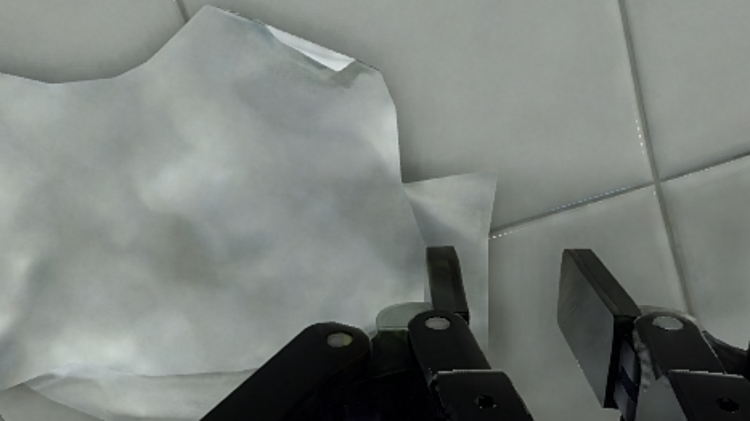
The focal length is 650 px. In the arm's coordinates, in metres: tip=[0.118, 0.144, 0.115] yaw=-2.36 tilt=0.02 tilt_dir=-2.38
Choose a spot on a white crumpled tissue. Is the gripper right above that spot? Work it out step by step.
White crumpled tissue: at (219, 143)
Where the gripper would land: (487, 246)
Error right in the image ~ -0.074 m
Error up in the image ~ 0.033 m
Image right, in the arm's axes = (cos(yaw), sin(yaw)) = (cos(-2.36), sin(-2.36)) = (-0.710, -0.704)
Image up, in the arm's axes = (-sin(yaw), cos(yaw)) = (0.704, -0.710)
Move = error right * image right + error up * image up = -0.074 * (-0.710, -0.704) + 0.033 * (0.704, -0.710) = (0.076, 0.029) m
Goal = tip + move = (0.118, 0.144) + (0.076, 0.029) = (0.194, 0.173) m
Distance to move = sqrt(0.076**2 + 0.029**2) = 0.081 m
Lined up (within 0.02 m)? 0.081 >= 0.02, so no
